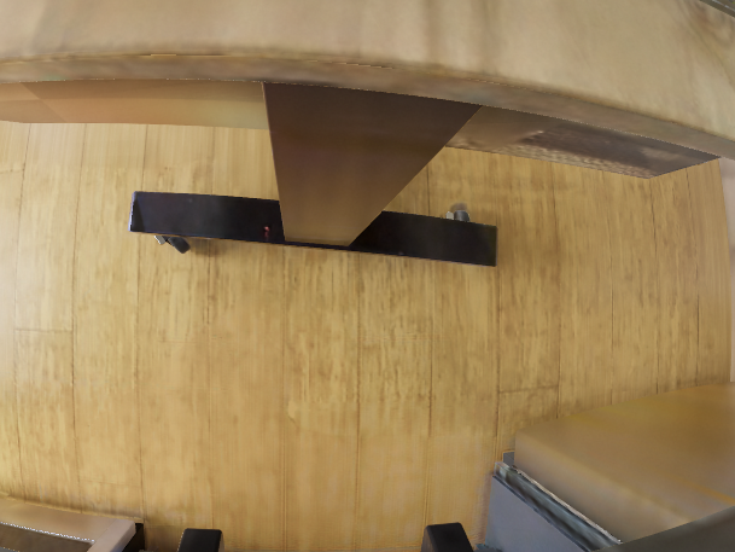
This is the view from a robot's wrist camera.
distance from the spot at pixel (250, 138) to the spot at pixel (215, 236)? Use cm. about 25.3cm
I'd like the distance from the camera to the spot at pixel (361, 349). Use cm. about 90.7cm
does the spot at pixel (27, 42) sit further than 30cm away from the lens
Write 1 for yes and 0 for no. 0
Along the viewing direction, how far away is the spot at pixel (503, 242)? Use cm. about 96.0cm
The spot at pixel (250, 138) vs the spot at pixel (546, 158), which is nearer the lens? the spot at pixel (546, 158)
